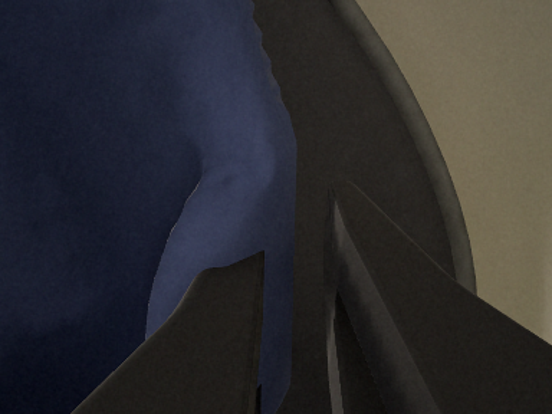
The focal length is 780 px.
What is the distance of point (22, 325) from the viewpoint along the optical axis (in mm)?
77

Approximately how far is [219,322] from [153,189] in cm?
2.1

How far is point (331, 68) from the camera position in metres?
0.160

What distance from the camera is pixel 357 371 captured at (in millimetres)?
91

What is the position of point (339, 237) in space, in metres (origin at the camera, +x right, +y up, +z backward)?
(0.007, -0.003, -0.088)

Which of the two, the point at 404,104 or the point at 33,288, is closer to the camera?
the point at 33,288

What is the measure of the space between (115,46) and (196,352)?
0.030m

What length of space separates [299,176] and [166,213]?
0.081 m

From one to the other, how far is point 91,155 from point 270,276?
0.083 feet

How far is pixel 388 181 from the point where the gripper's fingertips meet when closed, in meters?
0.066

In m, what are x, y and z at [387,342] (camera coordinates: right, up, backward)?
(0.009, -0.011, -0.065)

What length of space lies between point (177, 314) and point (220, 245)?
0.012m

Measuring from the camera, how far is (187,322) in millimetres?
67

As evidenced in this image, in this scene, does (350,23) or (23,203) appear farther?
(350,23)

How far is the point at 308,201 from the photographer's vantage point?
0.539 ft

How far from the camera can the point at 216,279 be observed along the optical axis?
0.249ft

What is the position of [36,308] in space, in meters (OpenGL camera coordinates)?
(-0.024, -0.010, -0.078)

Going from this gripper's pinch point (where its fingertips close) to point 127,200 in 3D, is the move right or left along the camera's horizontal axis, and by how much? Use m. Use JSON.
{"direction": "left", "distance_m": 0.018}

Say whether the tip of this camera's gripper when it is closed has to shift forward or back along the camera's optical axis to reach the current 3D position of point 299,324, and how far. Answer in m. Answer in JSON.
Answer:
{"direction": "forward", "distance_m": 0.068}

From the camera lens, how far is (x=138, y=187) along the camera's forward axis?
0.264 ft

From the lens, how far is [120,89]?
75 millimetres

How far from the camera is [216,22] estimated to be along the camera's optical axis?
0.256 ft

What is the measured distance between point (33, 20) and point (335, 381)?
5.4 centimetres

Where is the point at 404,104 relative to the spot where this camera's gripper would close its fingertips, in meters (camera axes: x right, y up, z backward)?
(0.025, 0.025, -0.062)
